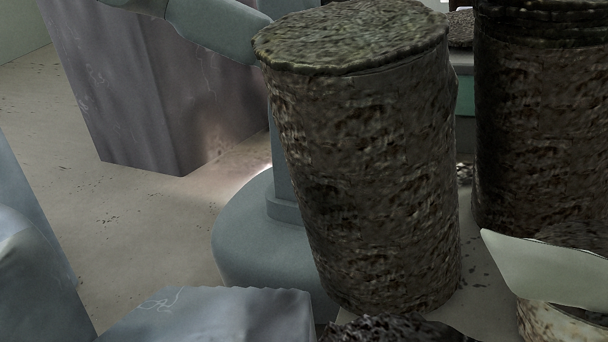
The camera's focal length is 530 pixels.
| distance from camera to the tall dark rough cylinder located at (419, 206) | 609 millimeters. |
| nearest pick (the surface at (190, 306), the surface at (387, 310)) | The surface at (387, 310). |
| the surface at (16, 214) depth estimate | 1135 millimeters. |
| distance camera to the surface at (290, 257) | 1397 millimeters. |
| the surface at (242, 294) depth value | 1289 millimeters. |
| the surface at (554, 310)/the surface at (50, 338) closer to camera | The surface at (554, 310). |
